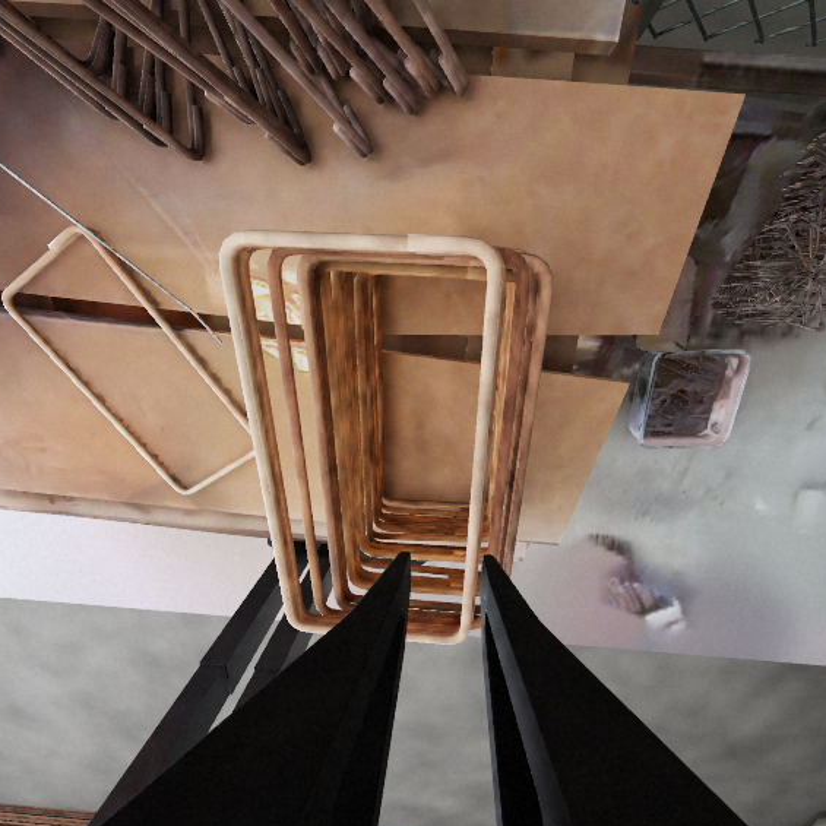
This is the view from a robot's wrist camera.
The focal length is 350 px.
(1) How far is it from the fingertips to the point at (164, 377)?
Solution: 29.7 cm.
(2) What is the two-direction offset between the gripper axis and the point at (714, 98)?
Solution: Right: 15.6 cm / up: 18.2 cm.
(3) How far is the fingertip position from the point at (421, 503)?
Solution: 20.2 cm.
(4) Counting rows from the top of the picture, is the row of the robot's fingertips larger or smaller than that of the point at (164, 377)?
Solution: Larger.
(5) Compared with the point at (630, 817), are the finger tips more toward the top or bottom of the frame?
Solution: Top.
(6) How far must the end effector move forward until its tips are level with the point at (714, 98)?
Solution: 19.1 cm.
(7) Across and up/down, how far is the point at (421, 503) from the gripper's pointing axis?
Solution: Left: 2.6 cm / down: 10.0 cm.
